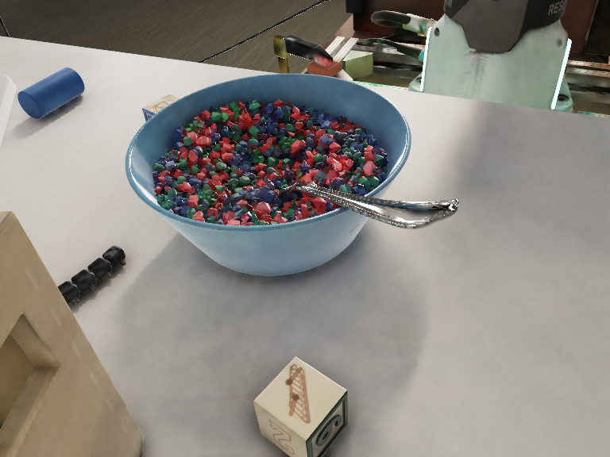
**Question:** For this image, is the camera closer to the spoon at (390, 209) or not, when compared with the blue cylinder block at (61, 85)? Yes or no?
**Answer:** Yes

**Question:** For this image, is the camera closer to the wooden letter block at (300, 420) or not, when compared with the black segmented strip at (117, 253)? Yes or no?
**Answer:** Yes

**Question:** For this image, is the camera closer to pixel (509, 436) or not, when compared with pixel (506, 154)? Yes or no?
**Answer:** Yes

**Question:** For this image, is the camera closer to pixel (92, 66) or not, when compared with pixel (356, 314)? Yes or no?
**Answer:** No

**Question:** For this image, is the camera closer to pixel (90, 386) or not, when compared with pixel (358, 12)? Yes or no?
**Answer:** Yes

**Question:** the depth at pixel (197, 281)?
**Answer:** In this image, the depth of pixel (197, 281) is roughly 12.8 in.

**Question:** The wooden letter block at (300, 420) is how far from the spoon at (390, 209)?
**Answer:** The real-world distance between the spoon at (390, 209) and the wooden letter block at (300, 420) is approximately 3.9 in.

